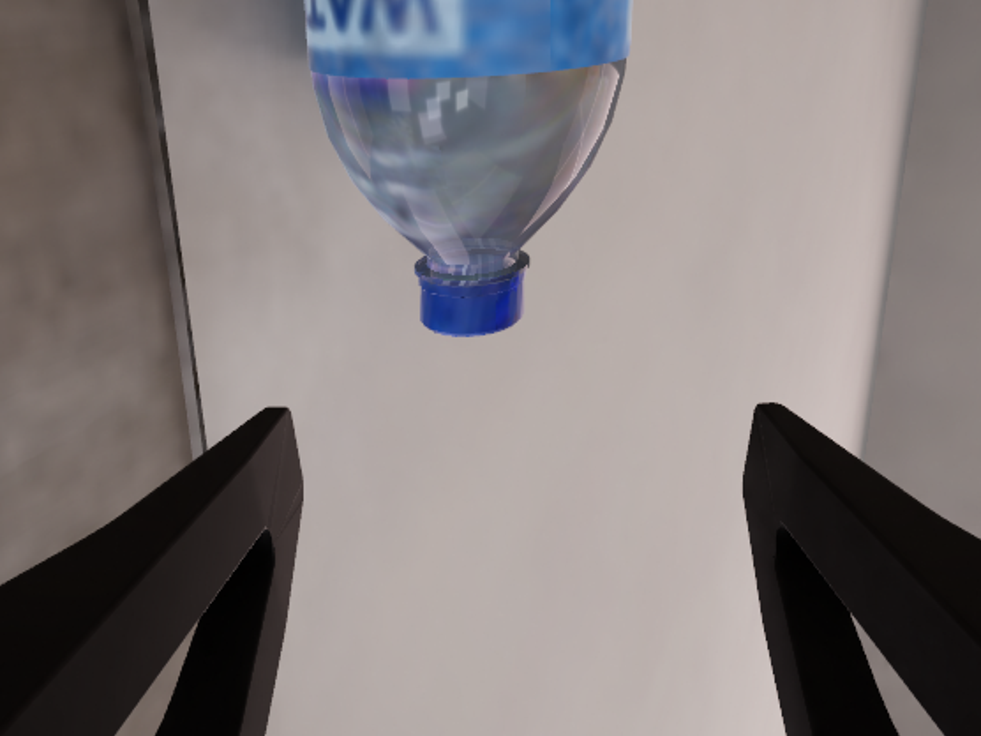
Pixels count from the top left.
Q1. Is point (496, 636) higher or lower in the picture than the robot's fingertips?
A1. Lower.

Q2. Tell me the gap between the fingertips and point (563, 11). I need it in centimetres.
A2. About 14 centimetres.

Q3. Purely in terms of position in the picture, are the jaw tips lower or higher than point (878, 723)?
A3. Higher.

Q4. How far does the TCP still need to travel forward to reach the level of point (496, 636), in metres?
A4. About 0.20 metres.

